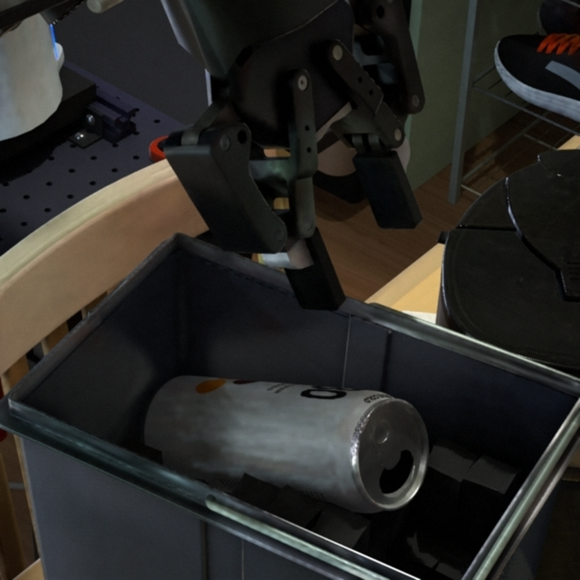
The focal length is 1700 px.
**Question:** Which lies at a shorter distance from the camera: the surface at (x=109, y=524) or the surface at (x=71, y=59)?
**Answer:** The surface at (x=109, y=524).

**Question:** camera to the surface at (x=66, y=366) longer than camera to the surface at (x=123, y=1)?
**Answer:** No.

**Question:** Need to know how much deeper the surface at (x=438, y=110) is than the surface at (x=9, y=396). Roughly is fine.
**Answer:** 6ft.

